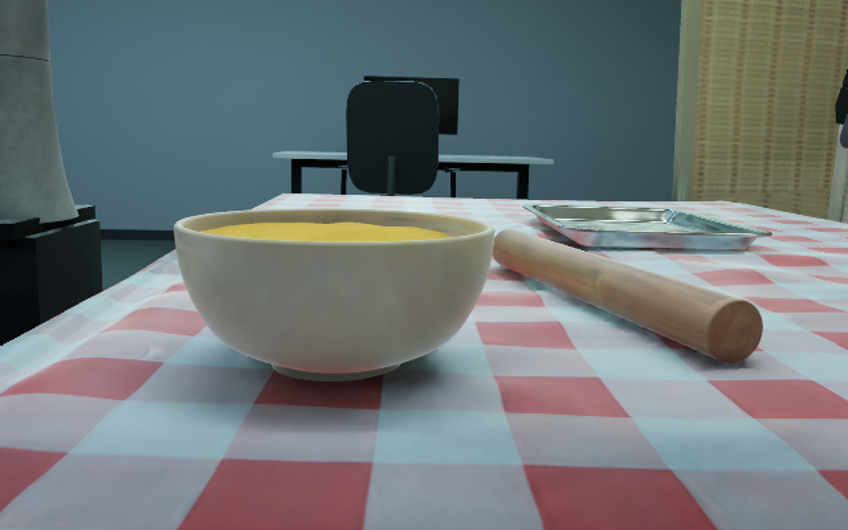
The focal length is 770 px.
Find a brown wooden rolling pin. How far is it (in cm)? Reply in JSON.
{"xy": [726, 321], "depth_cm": 30.0}
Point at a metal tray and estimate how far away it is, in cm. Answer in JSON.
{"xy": [596, 233], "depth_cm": 62.4}
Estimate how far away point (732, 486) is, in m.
0.197
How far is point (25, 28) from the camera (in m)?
0.649
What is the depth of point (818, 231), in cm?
80.8
